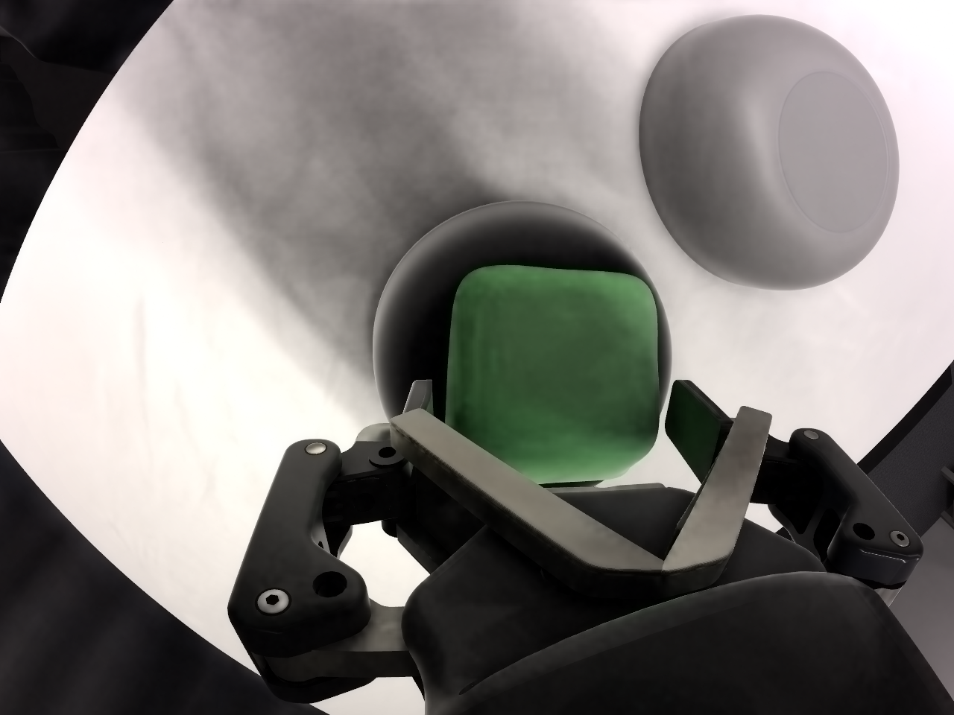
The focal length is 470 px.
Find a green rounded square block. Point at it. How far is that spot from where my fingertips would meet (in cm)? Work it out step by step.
Where the fingertips would meet: at (552, 388), depth ≈ 17.3 cm
Green rounded square block: at (557, 341), depth ≈ 15.9 cm
Ahead = object depth − fingertip depth = 15.9 − 17.3 = -1.4 cm
Right of the fingertips ≈ 0.0 cm
Down from the fingertips ≈ -1.7 cm
Straight-line distance = √(ahead² + right² + down²) = √((-1.4)² + 0.0² + (-1.7)²) = 2.2 cm
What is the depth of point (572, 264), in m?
0.190
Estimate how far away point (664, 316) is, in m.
0.215
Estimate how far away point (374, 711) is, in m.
0.423
